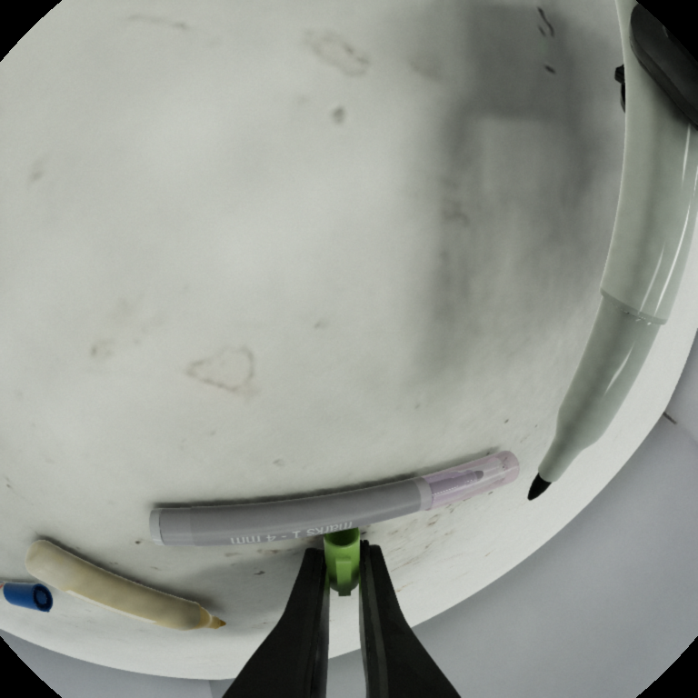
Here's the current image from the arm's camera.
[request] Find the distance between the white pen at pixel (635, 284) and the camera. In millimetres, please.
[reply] Approx. 23 millimetres.
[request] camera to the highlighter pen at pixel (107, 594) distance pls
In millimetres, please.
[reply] Approx. 62 millimetres.
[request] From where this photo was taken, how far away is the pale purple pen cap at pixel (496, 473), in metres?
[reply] Approx. 0.093 metres.
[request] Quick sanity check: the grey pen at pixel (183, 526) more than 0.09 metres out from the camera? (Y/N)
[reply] N.
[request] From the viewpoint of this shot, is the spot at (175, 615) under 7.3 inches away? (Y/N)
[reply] Y.
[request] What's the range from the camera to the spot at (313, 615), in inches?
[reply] Approx. 2.6 inches.
